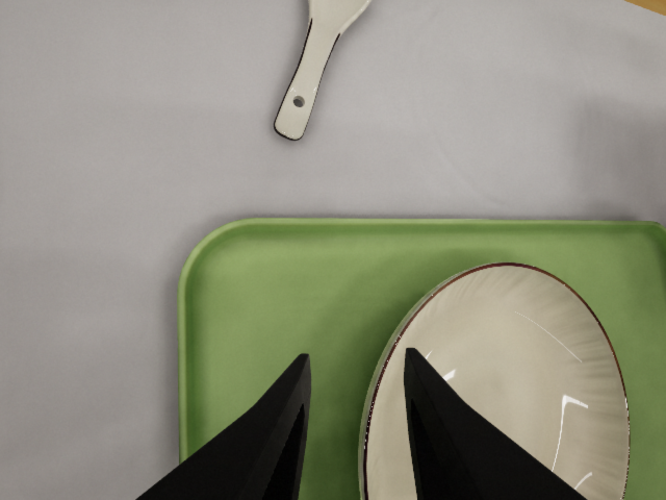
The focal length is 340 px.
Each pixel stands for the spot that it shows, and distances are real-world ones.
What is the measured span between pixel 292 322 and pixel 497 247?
0.480 feet

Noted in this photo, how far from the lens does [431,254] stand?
20.6cm

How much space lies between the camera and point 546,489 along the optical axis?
0.048m

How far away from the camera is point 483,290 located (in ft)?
0.639

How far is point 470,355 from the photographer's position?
19.7 centimetres

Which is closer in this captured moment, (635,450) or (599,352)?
(599,352)

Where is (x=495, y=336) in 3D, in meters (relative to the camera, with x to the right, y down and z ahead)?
(0.099, 0.053, 0.205)

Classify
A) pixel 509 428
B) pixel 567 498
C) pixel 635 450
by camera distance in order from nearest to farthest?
1. pixel 567 498
2. pixel 509 428
3. pixel 635 450

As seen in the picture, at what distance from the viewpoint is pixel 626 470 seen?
198mm

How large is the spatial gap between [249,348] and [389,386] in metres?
0.074

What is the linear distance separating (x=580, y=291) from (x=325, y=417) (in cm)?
20.8

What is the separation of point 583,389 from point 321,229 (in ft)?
0.648

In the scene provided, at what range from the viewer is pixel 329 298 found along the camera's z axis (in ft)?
0.589

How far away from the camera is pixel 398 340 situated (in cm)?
15.2

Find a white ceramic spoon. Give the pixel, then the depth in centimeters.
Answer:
(310, 71), 18.1 centimeters

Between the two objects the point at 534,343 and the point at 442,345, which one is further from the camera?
the point at 534,343

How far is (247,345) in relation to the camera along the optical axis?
6.38 inches

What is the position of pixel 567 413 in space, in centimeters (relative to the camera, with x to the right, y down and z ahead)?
(15.1, 10.5, 21.6)
